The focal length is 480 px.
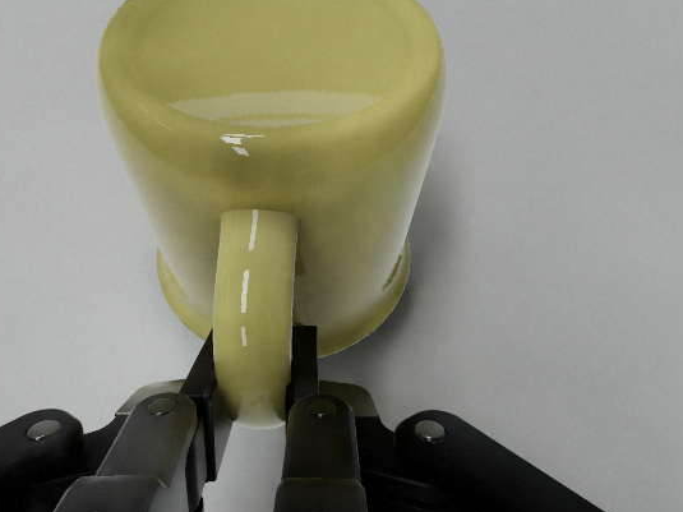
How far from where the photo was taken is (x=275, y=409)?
0.336 ft

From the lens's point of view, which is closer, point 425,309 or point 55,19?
point 425,309

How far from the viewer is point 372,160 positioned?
10.0cm

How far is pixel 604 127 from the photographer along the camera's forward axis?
22.6cm

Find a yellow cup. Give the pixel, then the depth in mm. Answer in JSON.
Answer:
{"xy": [345, 98], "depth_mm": 104}

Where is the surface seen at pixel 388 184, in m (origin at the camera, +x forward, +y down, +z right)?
(0.109, -0.016, 0.010)

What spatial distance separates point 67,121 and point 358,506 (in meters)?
0.22

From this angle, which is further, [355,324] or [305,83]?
[355,324]

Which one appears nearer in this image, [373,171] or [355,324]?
[373,171]

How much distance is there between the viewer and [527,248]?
0.680 ft

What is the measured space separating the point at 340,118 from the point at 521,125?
156mm

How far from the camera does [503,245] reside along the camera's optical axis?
207 mm

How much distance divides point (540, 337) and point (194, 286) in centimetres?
13.8

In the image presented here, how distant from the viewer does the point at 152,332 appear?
0.621 feet

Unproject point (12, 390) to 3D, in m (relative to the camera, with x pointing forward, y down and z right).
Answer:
(0.180, 0.053, -0.131)

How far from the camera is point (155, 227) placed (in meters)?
0.13

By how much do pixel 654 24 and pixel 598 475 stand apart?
0.21 m

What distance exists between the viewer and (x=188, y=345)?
0.618 ft
